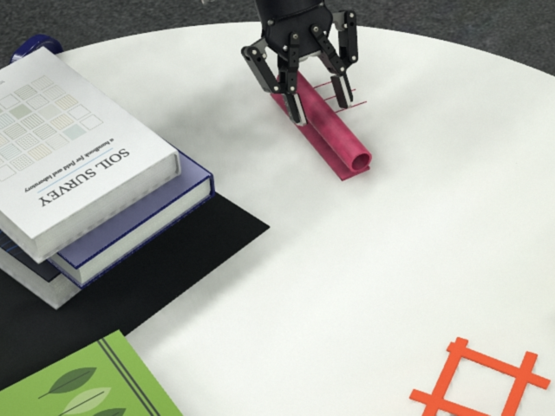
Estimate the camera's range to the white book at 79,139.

around 1.44 m

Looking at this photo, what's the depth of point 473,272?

around 1.45 m

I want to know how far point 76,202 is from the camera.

around 1.38 m

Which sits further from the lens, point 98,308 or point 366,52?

point 366,52

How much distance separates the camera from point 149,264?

around 1.48 m

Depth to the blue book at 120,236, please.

around 1.40 m

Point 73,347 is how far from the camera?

around 1.40 m

